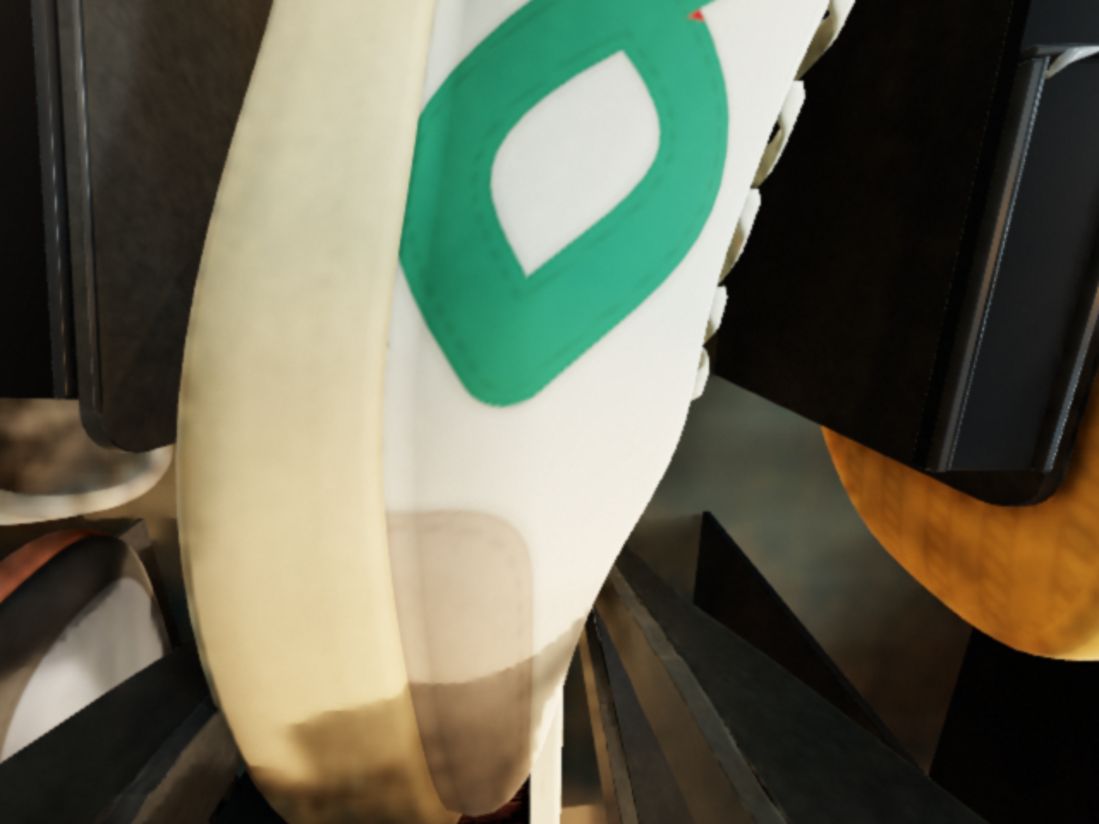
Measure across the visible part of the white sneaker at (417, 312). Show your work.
Real size ≈ 6.1 cm
Opposite edges: (201, 262), (705, 380)
Size in the image = √((705 - 201)² + (380 - 262)²) = 518 px
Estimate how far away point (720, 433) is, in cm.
21.9
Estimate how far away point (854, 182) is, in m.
0.13
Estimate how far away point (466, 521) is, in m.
0.04
